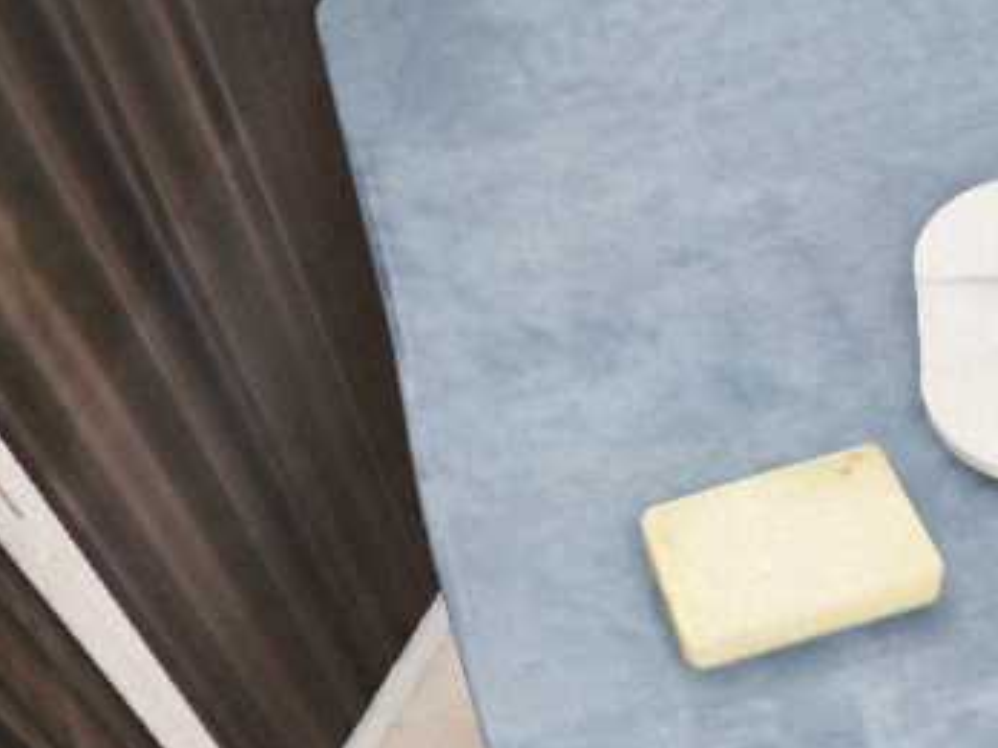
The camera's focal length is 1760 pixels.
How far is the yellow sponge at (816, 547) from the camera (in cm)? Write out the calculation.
Actual size ≈ 11.7 cm
Edge pixels: (661, 593), (919, 518)
Size in pixels = √((919 − 661)² + (593 − 518)²) = 269 px
Depth = focal length × actual size ÷ size in pixels = 1760 × 11.7 ÷ 269 = 76.6 cm
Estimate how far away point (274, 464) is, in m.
1.25
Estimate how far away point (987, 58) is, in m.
0.94
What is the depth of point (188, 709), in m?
1.24
